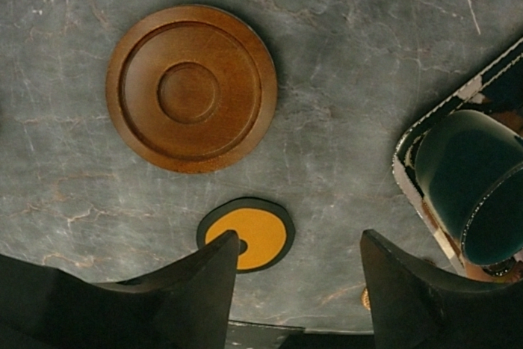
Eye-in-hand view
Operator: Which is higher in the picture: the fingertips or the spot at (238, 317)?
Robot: The fingertips.
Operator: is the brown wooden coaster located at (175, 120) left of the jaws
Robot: Yes.
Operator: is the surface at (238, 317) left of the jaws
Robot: Yes.
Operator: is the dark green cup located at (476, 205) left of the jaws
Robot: No.
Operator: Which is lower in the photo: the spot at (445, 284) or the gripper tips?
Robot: The spot at (445, 284).
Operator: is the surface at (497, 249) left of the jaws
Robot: No.
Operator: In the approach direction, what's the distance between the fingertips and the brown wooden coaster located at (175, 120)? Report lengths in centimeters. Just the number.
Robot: 6.9
